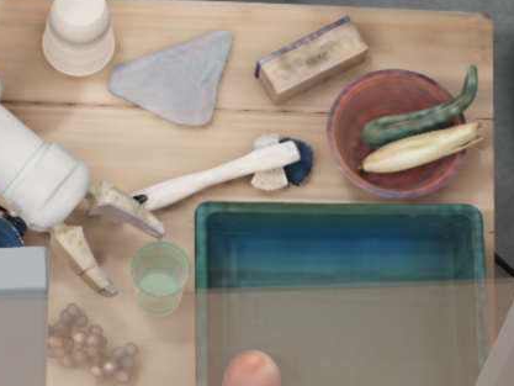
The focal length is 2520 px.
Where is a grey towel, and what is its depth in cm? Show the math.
Location: (185, 69)
Edges: (132, 59), (219, 82)
Span in pixels = sqrt((219 - 132)**2 + (82 - 59)**2) = 90 px
Actual span ~ 10.9 cm
Distance from the camera = focal length * actual span / span in pixels = 2520 * 10.9 / 90 = 305.2 cm
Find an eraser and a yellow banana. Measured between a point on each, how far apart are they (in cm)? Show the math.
Eraser: pixel (319, 49), depth ~ 303.1 cm
Yellow banana: pixel (382, 160), depth ~ 297.0 cm
Difference in the image plane ~ 15.1 cm
Depth difference = 303.1 - 297.0 = 6.1 cm
Straight-line distance = sqrt(difference in the image plane**2 + depth difference**2) = sqrt(15.1**2 + 6.1**2) = 16.3 cm
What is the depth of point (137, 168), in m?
3.016
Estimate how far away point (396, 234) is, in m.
2.964
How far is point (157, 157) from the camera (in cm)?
302.2
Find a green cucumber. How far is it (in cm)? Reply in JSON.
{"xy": [407, 122], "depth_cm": 297.3}
